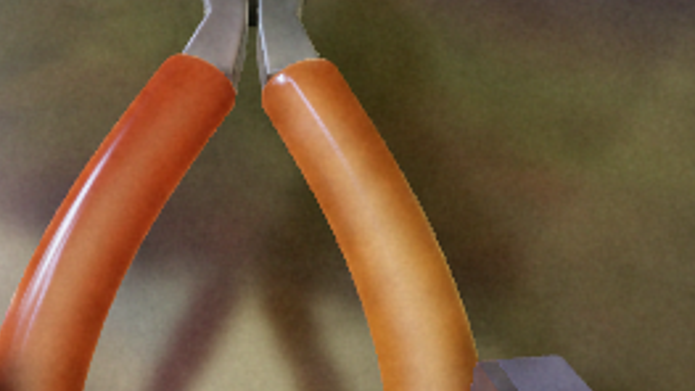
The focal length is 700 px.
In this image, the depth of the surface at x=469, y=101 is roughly 139 millimeters.
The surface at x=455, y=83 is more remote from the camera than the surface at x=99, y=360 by 40 millimeters.
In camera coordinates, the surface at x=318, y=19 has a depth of 147 millimeters.
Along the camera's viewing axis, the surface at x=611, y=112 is 142 millimeters out.
